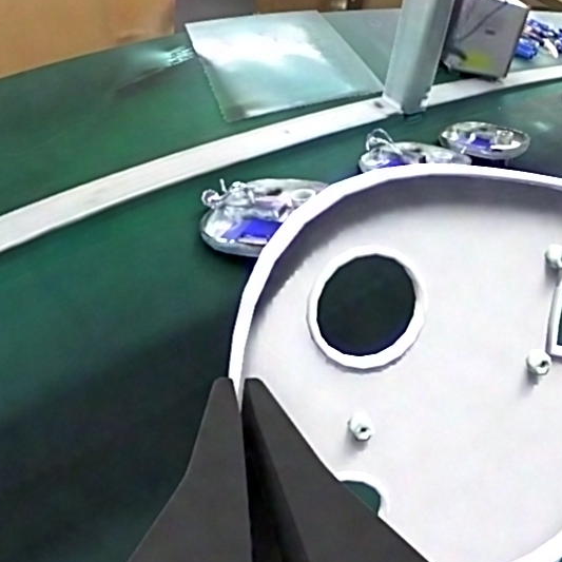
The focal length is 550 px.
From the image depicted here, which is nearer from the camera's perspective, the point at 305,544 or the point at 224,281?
the point at 305,544

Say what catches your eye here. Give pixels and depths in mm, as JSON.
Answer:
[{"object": "glossy plastic sheet", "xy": [315, 58], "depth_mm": 745}]

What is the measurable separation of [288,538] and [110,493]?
0.272m

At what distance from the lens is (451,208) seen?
4.14 inches

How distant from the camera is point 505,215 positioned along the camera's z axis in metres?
0.107

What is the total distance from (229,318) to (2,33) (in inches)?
43.37

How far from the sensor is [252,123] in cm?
57.9

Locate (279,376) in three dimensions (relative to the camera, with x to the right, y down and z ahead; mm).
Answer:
(0, 19, 108)

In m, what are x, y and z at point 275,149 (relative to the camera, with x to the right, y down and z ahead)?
(-0.003, -0.134, 0.549)

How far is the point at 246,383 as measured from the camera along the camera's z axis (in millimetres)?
99

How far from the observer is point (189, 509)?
0.060 metres

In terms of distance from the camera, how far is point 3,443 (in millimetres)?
301

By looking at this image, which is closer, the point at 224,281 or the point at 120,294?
the point at 120,294

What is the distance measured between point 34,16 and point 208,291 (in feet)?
3.574

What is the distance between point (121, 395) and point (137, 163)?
0.241 m

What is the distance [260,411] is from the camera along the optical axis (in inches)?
3.43

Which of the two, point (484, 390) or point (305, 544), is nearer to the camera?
point (305, 544)

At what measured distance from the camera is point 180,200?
490mm
